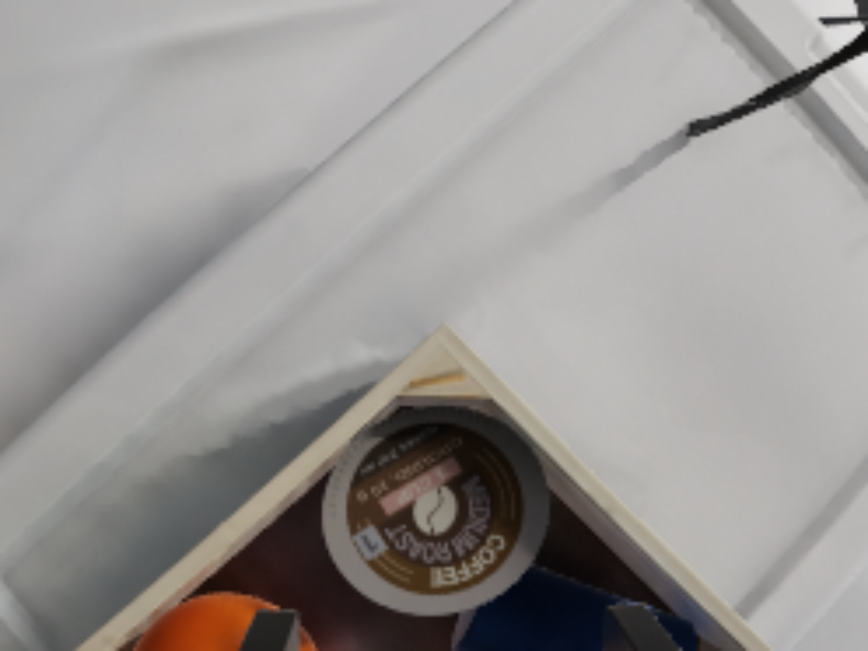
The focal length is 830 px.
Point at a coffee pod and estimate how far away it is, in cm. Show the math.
Position in the image: (425, 498)
Endpoints: (322, 511), (549, 511)
Size in the image = 549 - 322 = 227 px
Actual size ~ 5.0 cm
Depth = focal length * actual size / size in the image = 830 * 5.0 / 227 = 18.3 cm
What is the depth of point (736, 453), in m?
0.223
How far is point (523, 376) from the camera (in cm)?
22.7
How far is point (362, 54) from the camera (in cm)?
37.1
